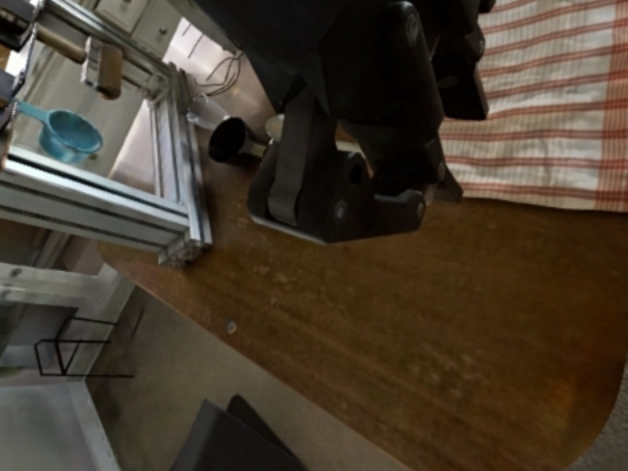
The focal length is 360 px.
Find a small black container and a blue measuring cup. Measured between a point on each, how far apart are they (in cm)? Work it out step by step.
Small black container: at (223, 147), depth ≈ 61.6 cm
Blue measuring cup: at (67, 139), depth ≈ 53.2 cm
Difference across the image ≈ 19.8 cm
Depth difference = 61.6 - 53.2 = 8.4 cm
Straight-line distance = √(difference across the image² + depth difference²) = √(19.8² + 8.4²) = 21.5 cm
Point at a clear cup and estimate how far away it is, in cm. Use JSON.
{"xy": [210, 108], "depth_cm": 60.0}
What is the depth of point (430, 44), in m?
0.11
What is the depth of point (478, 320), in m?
0.33
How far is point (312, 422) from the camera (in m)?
1.26
